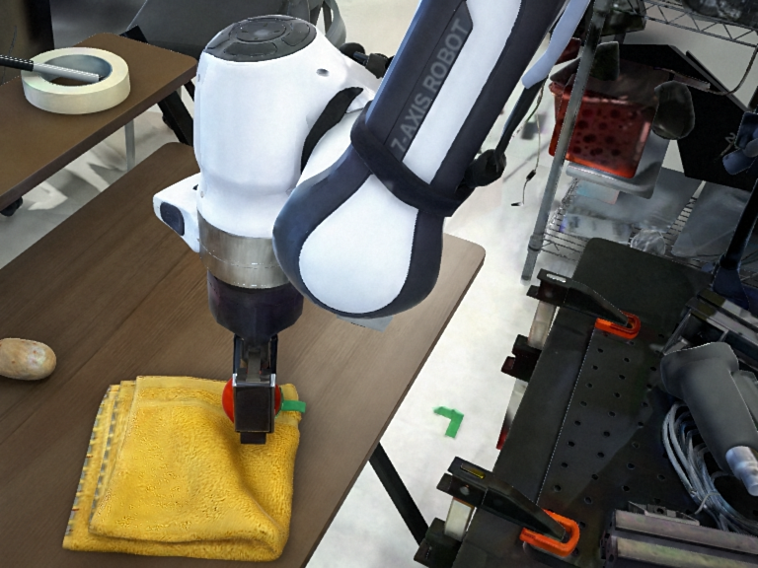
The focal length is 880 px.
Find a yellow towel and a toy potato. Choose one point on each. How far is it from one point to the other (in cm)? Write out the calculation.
Yellow towel: at (135, 501), depth ≈ 70.9 cm
Toy potato: at (12, 360), depth ≈ 79.6 cm
Gap across the image ≈ 17.2 cm
Depth gap = 79.6 - 70.9 = 8.7 cm
Straight-line distance = √(gap across the image² + depth gap²) = √(17.2² + 8.7²) = 19.3 cm
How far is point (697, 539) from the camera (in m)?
0.61
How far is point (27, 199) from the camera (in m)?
2.21
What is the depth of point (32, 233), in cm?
211.4
